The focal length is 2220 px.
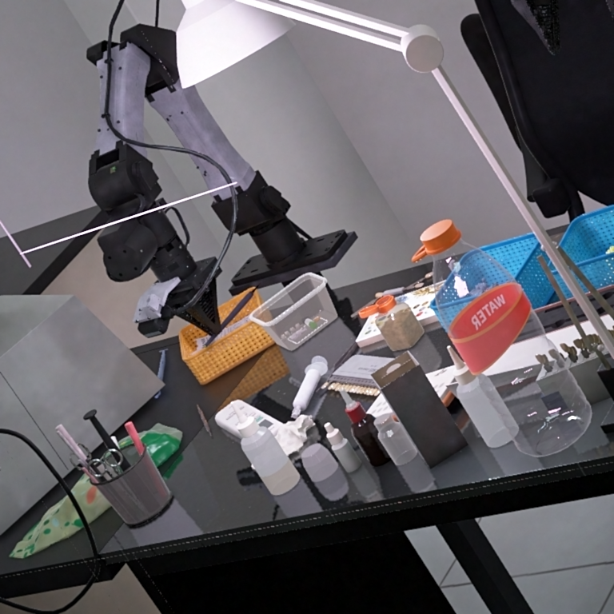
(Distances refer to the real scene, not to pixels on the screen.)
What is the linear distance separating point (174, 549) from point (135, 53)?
751 mm

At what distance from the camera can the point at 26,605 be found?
3.670m

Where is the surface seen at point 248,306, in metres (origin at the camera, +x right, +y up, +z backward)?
(-0.086, 0.001, -3.228)

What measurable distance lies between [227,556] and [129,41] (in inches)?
31.36

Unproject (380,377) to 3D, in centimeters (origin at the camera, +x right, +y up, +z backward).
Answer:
(8.4, -8.1, -253.5)

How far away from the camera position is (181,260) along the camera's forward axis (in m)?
3.043

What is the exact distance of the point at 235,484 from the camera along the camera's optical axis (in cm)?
277.6

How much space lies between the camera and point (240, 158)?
3263mm

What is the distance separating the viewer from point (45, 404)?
3.085 m

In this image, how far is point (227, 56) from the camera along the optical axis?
2608 mm

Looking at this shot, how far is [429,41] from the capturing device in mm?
2263

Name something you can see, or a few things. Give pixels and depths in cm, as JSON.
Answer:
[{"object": "dark grey box", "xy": [419, 417], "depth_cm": 250.0}, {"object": "large clear plastic bottle", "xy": [501, 339], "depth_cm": 232.1}, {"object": "yellow basket", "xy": [205, 367], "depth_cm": 311.9}, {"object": "clear plastic container", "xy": [289, 316], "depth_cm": 303.9}, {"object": "green plastic bag", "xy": [43, 529], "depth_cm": 294.9}]

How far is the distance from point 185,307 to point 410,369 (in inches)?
23.01

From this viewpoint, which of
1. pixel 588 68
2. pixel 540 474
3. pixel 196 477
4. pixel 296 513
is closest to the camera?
pixel 540 474

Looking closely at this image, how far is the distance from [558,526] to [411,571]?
73.1 cm

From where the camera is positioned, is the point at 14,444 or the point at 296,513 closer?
the point at 296,513

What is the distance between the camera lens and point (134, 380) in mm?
3163

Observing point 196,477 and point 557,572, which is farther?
point 557,572
